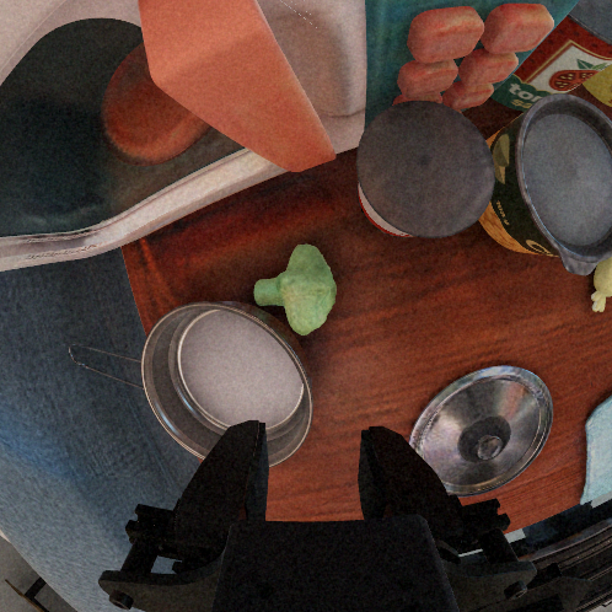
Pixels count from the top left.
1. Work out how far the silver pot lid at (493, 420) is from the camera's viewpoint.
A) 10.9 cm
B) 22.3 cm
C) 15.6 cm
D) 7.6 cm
C
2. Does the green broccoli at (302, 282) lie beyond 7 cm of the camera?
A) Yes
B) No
A
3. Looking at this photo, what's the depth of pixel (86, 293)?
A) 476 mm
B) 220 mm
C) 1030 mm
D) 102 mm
B
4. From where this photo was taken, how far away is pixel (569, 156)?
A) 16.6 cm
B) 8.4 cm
B
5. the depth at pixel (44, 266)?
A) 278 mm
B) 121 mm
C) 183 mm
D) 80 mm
C
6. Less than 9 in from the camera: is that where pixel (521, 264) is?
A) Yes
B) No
A
